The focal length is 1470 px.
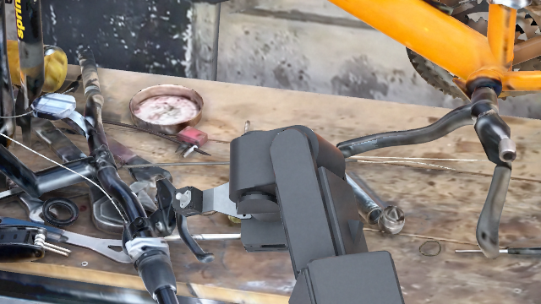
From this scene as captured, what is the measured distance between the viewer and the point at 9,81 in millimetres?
1757

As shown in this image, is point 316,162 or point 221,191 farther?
point 221,191

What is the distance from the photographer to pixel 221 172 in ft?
6.281

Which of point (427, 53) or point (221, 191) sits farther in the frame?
point (427, 53)

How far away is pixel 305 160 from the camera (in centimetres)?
141.5

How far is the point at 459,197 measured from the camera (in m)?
1.874

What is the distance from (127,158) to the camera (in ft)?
6.305

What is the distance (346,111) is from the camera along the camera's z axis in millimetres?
2032

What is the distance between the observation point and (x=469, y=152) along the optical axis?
1.954m

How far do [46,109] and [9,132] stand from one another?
5.5 centimetres

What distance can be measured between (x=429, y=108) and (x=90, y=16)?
517 mm

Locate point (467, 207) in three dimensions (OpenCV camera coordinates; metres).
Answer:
(0.249, 0.070, 1.857)

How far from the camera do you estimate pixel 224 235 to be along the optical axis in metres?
1.777

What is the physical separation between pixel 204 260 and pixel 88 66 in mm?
515

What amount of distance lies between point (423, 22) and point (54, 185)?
0.508 m

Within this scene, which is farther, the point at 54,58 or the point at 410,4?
the point at 54,58

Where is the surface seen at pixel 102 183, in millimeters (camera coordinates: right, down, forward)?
(-207, 39, 1816)
